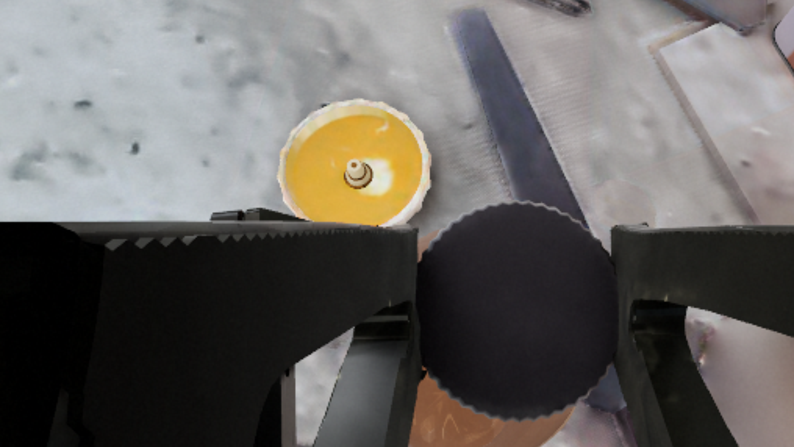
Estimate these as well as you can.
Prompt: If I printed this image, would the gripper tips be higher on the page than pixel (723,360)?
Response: yes

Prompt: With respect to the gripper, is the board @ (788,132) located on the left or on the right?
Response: right

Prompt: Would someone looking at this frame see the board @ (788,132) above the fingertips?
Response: yes

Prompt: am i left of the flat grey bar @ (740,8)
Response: yes

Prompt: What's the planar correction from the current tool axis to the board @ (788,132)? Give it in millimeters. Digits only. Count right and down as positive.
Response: (216, 41)

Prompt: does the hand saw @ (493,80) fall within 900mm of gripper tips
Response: yes

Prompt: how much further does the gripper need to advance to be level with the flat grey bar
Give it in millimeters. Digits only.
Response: 377

